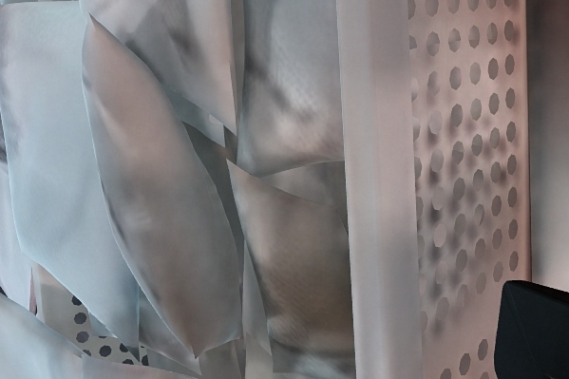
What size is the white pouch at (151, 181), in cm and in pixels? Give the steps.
Actual size ≈ 12.5 cm
Edge pixels: (86, 25), (220, 344)
Size in the image = √((220 − 86)² + (344 − 25)²) = 346 px
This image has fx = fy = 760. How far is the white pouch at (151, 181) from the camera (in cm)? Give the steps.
Distance = focal length × actual size / size in the image = 760 × 12.5 / 346 = 27.5 cm
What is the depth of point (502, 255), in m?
0.27
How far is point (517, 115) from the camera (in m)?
0.27
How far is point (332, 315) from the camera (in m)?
0.25
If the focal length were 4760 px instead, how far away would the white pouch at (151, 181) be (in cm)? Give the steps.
Distance = focal length × actual size / size in the image = 4760 × 12.5 / 346 = 172.0 cm
